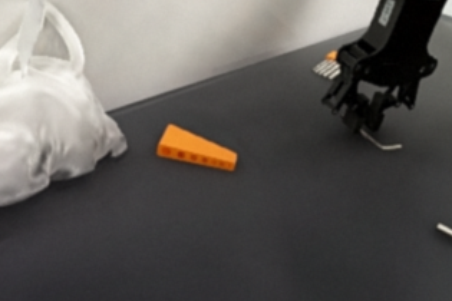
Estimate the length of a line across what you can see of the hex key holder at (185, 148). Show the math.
Real span ≈ 5.7 cm
Opposite edges: (160, 139), (236, 155)
Span in pixels = √((236 − 160)² + (155 − 139)²) = 78 px
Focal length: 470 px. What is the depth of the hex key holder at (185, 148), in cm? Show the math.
Depth = focal length × real span / span in pixels = 470 × 5.7 / 78 = 34.3 cm
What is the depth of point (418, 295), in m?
0.266
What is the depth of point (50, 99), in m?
0.262
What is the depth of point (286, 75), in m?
0.530
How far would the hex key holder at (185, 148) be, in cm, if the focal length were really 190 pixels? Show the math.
Depth = focal length × real span / span in pixels = 190 × 5.7 / 78 = 13.9 cm
